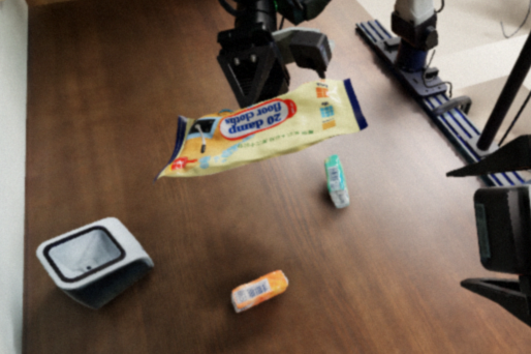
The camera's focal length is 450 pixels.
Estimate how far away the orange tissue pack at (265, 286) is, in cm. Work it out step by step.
Physical size ≈ 7.7 cm
Edge pixels: (232, 302), (285, 277)
Apparent size = sqrt((285 - 232)^2 + (302 - 277)^2) = 59 px
Depth = focal length * physical size / apparent size = 450 * 7.7 / 59 = 58.7 cm
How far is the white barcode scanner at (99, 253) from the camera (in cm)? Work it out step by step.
Physical size ≈ 11.7 cm
Edge pixels: (57, 285), (130, 232)
Apparent size = sqrt((130 - 57)^2 + (285 - 232)^2) = 90 px
Depth = focal length * physical size / apparent size = 450 * 11.7 / 90 = 58.5 cm
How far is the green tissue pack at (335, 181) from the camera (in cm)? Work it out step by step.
Physical size ≈ 8.8 cm
Edge pixels: (330, 155), (341, 208)
Apparent size = sqrt((341 - 330)^2 + (208 - 155)^2) = 54 px
Depth = focal length * physical size / apparent size = 450 * 8.8 / 54 = 73.3 cm
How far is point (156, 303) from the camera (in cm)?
61.7
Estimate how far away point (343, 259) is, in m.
0.677
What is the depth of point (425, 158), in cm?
82.6
